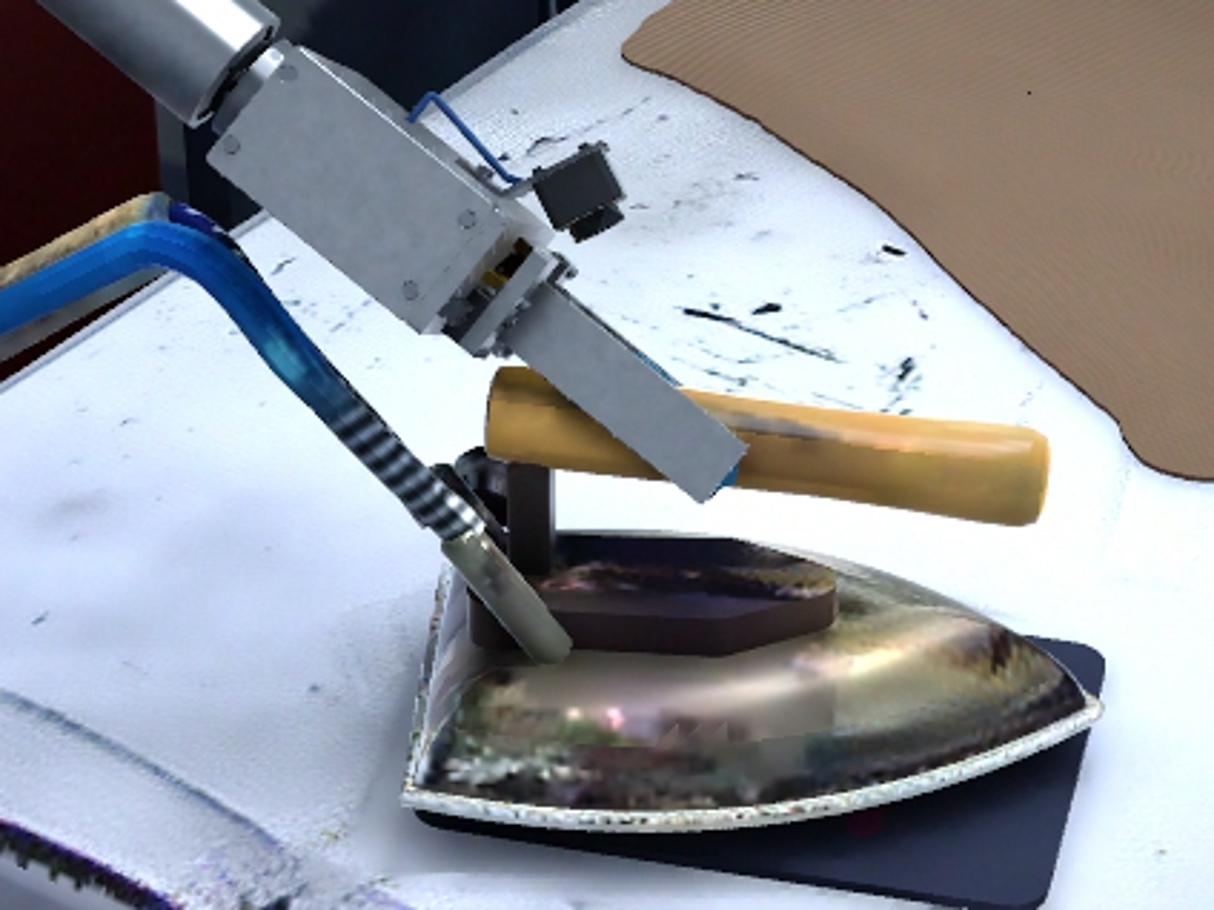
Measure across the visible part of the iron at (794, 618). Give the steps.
Real size ≈ 19.2 cm
Opposite edges: (438, 588), (1027, 639)
Apparent size = sqrt((1027 - 438)^2 + (639 - 588)^2) = 591 px
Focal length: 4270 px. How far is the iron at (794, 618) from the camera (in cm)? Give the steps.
Depth = focal length * real size / apparent size = 4270 * 19.2 / 591 = 138.7 cm
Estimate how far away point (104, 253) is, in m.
1.316
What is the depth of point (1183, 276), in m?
1.614
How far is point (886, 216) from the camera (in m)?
1.668
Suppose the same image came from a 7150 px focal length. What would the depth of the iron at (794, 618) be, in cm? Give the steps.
Depth = focal length * real size / apparent size = 7150 * 19.2 / 591 = 232.3 cm
